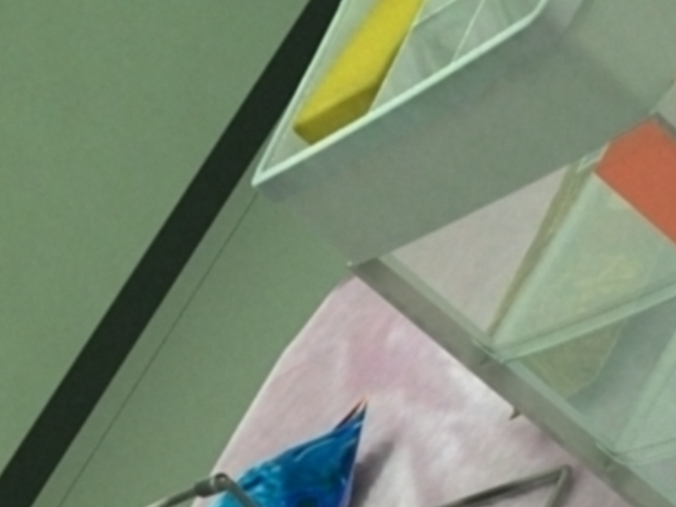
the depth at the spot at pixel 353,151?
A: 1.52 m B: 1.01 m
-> B
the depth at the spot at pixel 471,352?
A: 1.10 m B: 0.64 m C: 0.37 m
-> A
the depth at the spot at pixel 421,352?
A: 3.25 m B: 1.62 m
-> B
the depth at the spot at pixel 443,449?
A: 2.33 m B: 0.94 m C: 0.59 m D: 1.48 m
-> D
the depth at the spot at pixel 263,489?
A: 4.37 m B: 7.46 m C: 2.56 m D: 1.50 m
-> D
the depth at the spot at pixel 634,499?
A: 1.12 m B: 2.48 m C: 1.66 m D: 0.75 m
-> A
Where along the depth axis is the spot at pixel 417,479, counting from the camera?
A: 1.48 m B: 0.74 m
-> A
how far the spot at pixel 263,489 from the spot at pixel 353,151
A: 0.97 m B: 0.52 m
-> B
